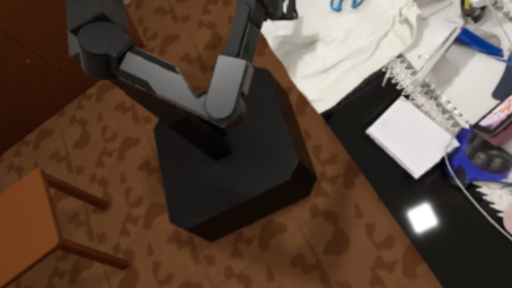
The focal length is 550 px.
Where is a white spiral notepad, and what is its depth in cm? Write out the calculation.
Pixel: (391, 134)
Edge pixels: (392, 157), (429, 117)
Size in pixels = √((429 − 392)² + (157 − 117)²) = 54 px
True size ≈ 14.7 cm
Distance from the camera = focal length × true size ÷ size in pixels = 550 × 14.7 ÷ 54 = 149.7 cm
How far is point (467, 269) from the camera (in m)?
1.284
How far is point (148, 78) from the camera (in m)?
1.428
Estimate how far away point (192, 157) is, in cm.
237.6
